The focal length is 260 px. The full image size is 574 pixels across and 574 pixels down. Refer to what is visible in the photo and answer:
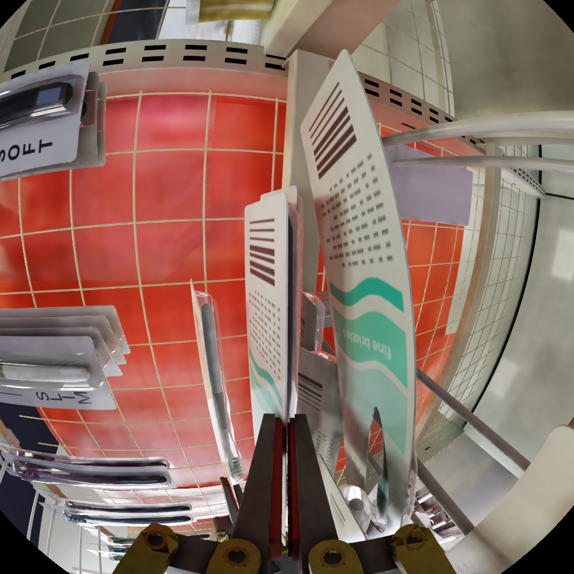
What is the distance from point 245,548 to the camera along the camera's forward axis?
3.7cm

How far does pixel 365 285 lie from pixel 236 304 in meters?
0.237

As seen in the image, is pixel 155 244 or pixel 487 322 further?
pixel 487 322

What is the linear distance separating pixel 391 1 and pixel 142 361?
403mm

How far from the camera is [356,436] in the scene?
95 millimetres

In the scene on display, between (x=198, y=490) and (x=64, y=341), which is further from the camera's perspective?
(x=198, y=490)

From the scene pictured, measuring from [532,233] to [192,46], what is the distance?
0.875 m

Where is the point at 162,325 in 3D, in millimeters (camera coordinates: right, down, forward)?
(-144, 46, 273)

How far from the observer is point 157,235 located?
8.94 inches

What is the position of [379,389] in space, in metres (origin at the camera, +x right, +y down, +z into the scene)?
(0.029, 0.033, 0.074)

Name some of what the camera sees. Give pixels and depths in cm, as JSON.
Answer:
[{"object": "wire grid display panel", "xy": [205, 149], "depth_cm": 19.7}, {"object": "pack", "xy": [32, 377], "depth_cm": 8.2}]

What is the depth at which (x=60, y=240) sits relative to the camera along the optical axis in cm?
18.7

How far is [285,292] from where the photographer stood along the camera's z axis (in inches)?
3.18

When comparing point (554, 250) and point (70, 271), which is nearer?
point (70, 271)

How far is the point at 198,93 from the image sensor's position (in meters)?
0.175

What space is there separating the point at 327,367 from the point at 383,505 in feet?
0.246

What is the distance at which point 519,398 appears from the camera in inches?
21.15

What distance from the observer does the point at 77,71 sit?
58 millimetres
